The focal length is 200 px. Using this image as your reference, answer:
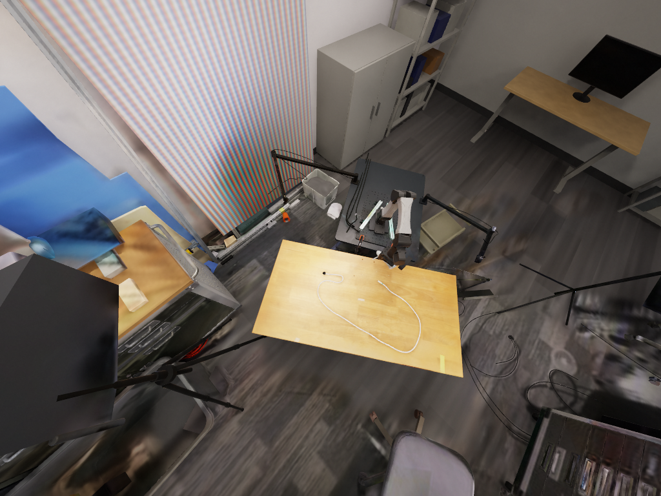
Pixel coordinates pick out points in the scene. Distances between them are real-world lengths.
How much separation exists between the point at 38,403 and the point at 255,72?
1.66 m

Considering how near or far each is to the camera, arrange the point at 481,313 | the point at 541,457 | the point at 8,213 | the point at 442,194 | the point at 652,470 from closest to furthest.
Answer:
1. the point at 8,213
2. the point at 652,470
3. the point at 541,457
4. the point at 481,313
5. the point at 442,194

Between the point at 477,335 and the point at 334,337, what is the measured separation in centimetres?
160.7

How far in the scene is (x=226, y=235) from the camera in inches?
85.78

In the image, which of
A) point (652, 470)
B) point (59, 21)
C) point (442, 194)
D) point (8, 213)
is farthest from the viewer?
point (442, 194)

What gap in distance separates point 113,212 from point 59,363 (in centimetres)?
106.1

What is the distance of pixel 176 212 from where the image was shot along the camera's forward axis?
140.2 cm

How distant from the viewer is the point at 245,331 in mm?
1808

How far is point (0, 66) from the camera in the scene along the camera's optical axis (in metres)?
0.74

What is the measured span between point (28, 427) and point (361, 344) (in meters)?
1.10

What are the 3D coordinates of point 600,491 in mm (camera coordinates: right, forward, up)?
(1450, 1095, -1305)

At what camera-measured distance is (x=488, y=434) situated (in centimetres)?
162.9

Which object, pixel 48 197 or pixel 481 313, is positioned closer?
pixel 48 197

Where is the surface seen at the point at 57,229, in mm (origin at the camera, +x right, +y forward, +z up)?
(-1344, 1002, 90)

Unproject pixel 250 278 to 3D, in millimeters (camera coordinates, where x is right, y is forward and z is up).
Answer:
(-786, 2009, -296)

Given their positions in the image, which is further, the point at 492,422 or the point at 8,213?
the point at 492,422

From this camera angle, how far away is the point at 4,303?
0.42 meters

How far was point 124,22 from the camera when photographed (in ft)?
2.68

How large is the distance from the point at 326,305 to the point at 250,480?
1.39 metres

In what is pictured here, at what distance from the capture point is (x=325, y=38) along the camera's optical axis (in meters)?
1.78

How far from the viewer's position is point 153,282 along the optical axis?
1.01 metres

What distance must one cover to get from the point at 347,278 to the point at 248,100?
1.34 m

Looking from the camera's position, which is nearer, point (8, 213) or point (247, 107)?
point (8, 213)
